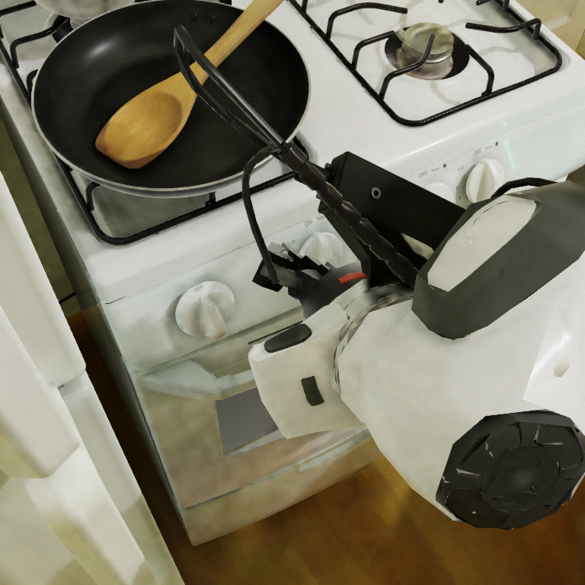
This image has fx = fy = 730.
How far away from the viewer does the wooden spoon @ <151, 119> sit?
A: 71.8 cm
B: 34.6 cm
A: 71.8 cm

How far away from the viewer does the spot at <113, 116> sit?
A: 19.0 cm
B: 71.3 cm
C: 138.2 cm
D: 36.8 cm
B: 71.3 cm

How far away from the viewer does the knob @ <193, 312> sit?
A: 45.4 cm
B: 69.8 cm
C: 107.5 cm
B: 69.8 cm

